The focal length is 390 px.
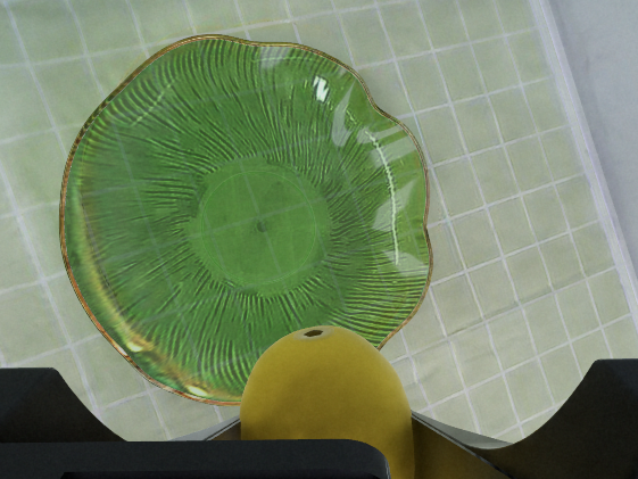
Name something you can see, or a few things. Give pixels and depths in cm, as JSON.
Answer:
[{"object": "green plate", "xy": [241, 226], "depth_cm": 27.7}]

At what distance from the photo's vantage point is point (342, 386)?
0.372 feet

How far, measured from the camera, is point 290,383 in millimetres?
115

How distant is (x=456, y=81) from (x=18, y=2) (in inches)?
12.47

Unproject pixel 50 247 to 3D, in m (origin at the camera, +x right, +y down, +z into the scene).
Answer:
(-0.174, 0.006, 0.253)

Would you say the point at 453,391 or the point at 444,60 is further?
the point at 444,60

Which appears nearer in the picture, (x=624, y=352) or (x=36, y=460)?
(x=36, y=460)

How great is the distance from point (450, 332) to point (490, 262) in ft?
0.222

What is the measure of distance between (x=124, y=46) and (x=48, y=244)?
0.472 ft

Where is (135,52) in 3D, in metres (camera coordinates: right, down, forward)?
(-0.126, -0.127, 0.278)

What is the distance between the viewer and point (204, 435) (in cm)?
10.1

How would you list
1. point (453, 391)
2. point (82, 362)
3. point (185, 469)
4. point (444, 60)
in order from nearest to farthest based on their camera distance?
point (185, 469), point (82, 362), point (453, 391), point (444, 60)

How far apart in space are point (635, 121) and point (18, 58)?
45.1 centimetres

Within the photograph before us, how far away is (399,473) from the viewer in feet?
0.378

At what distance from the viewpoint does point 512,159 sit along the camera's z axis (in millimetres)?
333

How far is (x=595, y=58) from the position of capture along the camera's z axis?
0.332 meters

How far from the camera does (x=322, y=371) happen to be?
0.116m

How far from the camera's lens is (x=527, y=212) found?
1.086 feet
